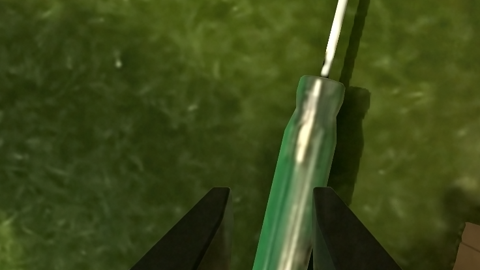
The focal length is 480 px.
fingertip-to-point (327, 115) distance ... 9 cm
fingertip-to-point (272, 203) distance ... 8 cm
